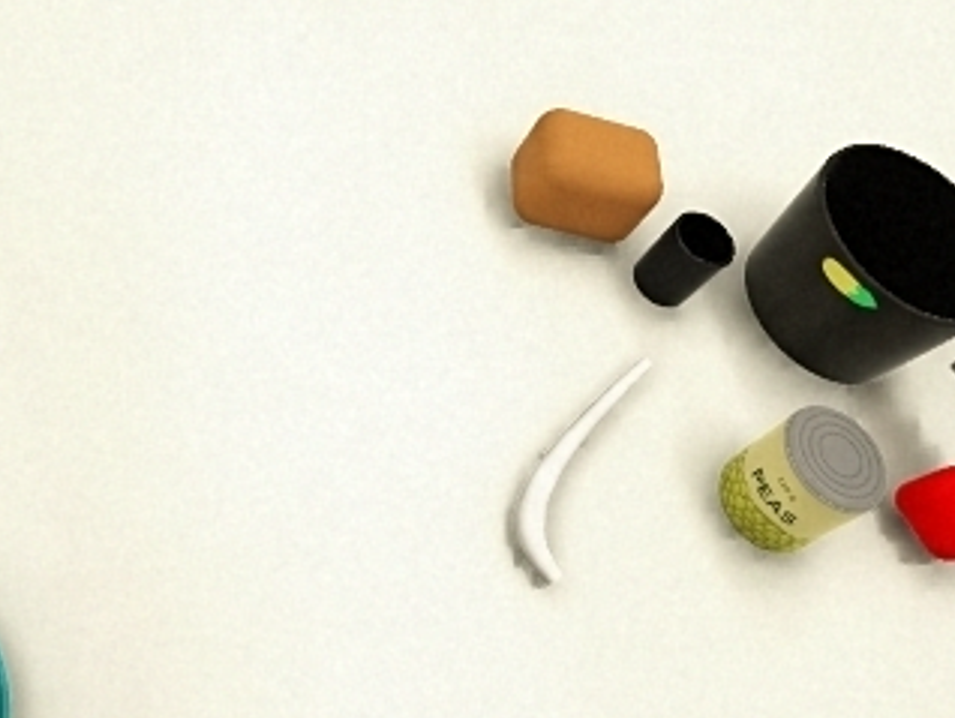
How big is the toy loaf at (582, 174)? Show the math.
True size: about 6.9 cm
Edge pixels: (513, 157), (663, 195)
Size in pixels = sqrt((663 - 513)^2 + (195 - 157)^2) = 155 px
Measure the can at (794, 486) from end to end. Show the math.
True size: about 6.3 cm
Edge pixels: (736, 525), (870, 436)
Size in pixels = sqrt((870 - 736)^2 + (525 - 436)^2) = 161 px
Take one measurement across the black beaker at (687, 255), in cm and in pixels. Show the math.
True size: about 4.7 cm
Edge pixels: (645, 298), (720, 223)
Size in pixels = sqrt((720 - 645)^2 + (298 - 223)^2) = 106 px
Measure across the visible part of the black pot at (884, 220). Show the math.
True size: about 8.6 cm
Edge pixels: (795, 195), (942, 342)
Size in pixels = sqrt((942 - 795)^2 + (342 - 195)^2) = 208 px
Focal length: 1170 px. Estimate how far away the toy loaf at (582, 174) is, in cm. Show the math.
Distance from the camera = focal length * true size / size in pixels = 1170 * 6.9 / 155 = 52.1 cm
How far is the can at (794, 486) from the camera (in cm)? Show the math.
Distance from the camera = focal length * true size / size in pixels = 1170 * 6.3 / 161 = 45.8 cm
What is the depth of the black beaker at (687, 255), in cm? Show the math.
Distance from the camera = focal length * true size / size in pixels = 1170 * 4.7 / 106 = 51.9 cm
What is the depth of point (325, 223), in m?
0.50
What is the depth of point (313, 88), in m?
0.55
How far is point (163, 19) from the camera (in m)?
0.55
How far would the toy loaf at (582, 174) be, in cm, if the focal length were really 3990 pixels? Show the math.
Distance from the camera = focal length * true size / size in pixels = 3990 * 6.9 / 155 = 177.6 cm
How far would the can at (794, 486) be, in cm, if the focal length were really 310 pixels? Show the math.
Distance from the camera = focal length * true size / size in pixels = 310 * 6.3 / 161 = 12.1 cm
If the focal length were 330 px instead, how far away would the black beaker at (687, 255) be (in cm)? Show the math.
Distance from the camera = focal length * true size / size in pixels = 330 * 4.7 / 106 = 14.6 cm
